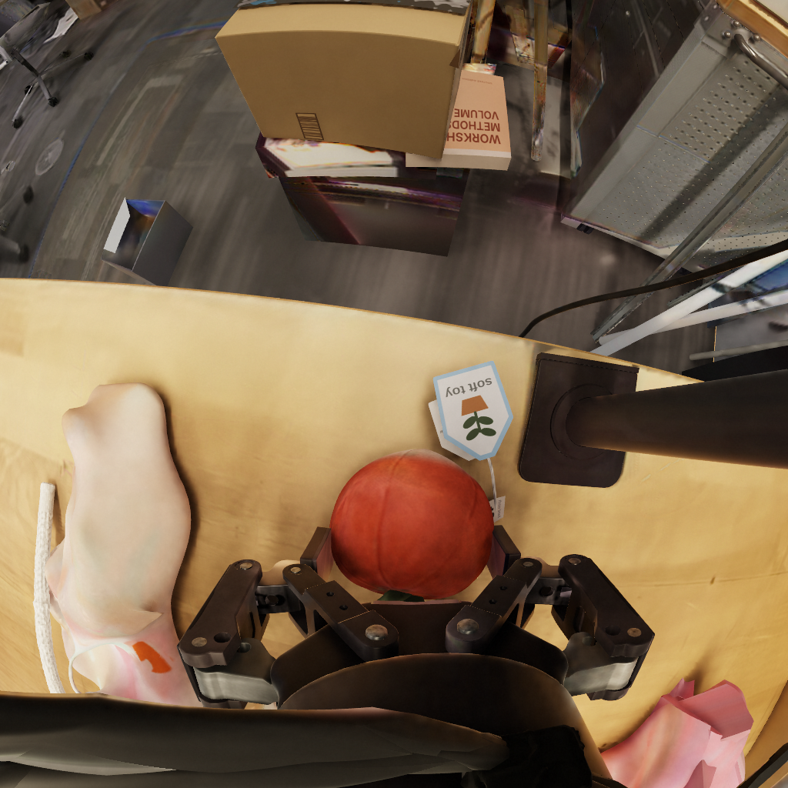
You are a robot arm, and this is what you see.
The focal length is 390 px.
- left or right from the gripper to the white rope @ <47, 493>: Left
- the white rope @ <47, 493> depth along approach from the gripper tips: 0.7 inches
